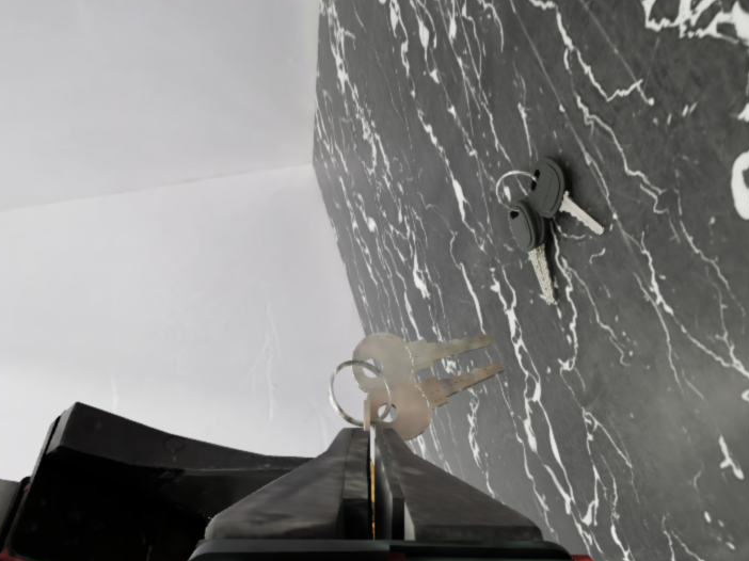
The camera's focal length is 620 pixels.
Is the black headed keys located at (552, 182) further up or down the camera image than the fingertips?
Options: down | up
up
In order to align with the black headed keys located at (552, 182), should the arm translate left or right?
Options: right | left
right
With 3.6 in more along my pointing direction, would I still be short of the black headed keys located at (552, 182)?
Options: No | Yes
Yes
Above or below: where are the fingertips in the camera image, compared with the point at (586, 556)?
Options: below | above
above
